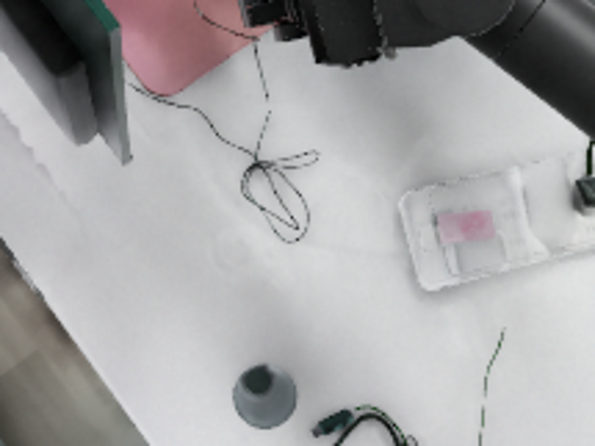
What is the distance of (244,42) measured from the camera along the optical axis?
1170 millimetres

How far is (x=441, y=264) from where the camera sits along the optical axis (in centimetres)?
112.9

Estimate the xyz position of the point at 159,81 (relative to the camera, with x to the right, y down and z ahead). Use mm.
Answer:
(-150, -153, 1155)

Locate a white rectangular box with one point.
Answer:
(549, 223)

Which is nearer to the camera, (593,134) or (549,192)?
(593,134)

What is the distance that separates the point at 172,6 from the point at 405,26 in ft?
1.65

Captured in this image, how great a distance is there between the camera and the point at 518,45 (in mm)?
748

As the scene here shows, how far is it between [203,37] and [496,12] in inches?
20.54

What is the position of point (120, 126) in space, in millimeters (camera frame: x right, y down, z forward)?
(-149, -81, 899)

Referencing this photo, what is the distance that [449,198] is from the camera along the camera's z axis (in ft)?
3.73

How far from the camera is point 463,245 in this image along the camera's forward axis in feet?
3.71

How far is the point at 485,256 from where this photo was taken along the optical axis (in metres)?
1.13

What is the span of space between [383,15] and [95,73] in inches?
9.33

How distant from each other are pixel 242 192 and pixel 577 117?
0.46 m

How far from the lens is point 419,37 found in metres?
0.72

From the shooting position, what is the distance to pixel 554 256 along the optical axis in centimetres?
114.4

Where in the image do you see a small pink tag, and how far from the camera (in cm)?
(480,231), 113.3 cm
